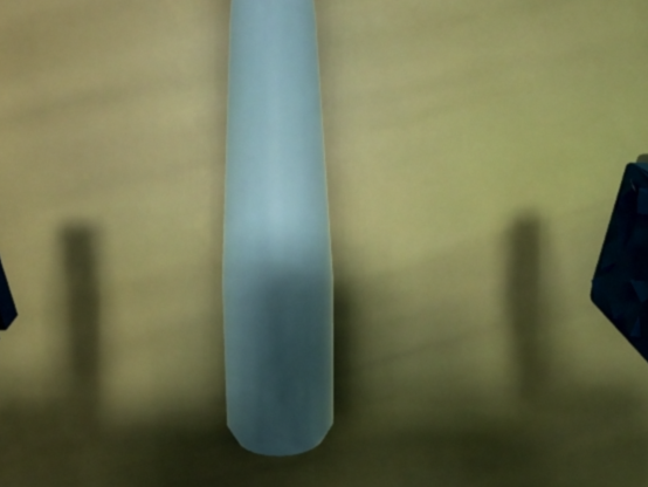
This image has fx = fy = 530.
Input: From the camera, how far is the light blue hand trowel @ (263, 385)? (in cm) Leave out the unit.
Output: 9.7
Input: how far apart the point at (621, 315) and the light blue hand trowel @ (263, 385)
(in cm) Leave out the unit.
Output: 5.9
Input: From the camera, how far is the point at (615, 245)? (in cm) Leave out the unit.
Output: 7.7
